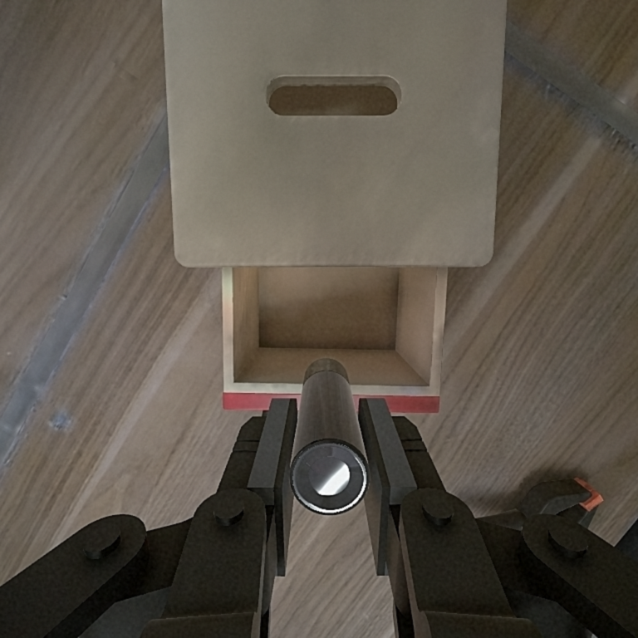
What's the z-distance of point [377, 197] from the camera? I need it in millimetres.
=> 172 millimetres
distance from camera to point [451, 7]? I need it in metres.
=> 0.162 metres
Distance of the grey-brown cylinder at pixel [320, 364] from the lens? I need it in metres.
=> 0.149 metres
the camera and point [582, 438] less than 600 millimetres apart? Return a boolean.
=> true
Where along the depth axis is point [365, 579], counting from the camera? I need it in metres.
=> 0.319 metres
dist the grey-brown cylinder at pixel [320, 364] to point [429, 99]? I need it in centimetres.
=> 12.6 centimetres
